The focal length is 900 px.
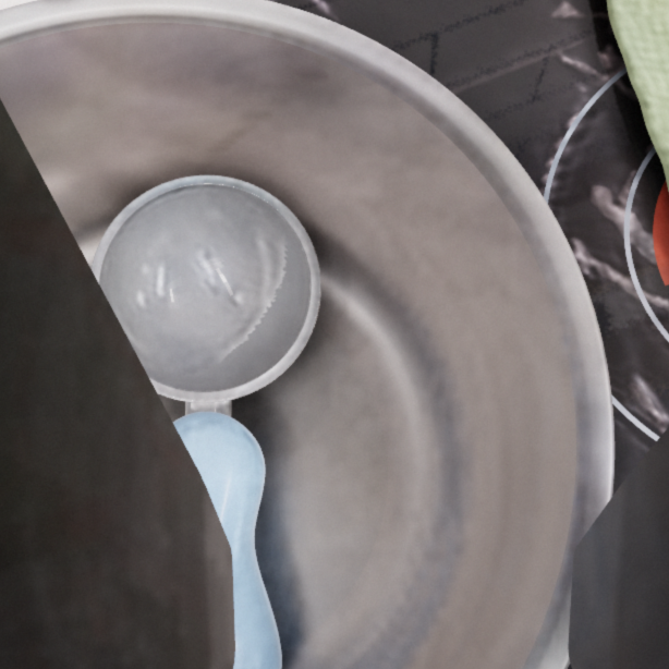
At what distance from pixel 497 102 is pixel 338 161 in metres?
0.043

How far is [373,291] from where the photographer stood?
0.158 m

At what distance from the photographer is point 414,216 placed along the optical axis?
0.462 feet

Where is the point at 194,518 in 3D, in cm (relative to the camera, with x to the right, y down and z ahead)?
(-1.0, 1.4, 6.7)

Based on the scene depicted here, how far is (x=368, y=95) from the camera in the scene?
0.124m

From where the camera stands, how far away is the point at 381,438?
6.03 inches

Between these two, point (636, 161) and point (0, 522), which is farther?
point (636, 161)

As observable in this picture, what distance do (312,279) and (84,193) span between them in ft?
0.148

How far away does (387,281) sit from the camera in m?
0.156

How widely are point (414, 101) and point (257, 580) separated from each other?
0.072m

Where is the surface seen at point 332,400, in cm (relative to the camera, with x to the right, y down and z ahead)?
(0.0, 1.1, 15.5)

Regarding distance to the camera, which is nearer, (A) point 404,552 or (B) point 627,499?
(B) point 627,499

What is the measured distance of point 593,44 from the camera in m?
0.173

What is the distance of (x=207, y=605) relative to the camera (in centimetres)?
7.1

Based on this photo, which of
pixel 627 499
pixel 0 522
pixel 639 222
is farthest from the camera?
pixel 639 222

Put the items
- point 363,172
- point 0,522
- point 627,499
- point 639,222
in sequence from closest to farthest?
1. point 0,522
2. point 627,499
3. point 363,172
4. point 639,222

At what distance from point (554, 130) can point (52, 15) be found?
0.297 ft

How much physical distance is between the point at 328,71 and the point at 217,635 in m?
0.079

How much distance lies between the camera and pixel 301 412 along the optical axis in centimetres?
15.5

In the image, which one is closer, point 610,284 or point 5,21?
point 5,21

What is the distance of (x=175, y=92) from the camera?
13.9 centimetres

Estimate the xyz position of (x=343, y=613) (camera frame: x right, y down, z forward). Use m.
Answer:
(0.002, 0.046, 0.146)

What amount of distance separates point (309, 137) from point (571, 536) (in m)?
0.074
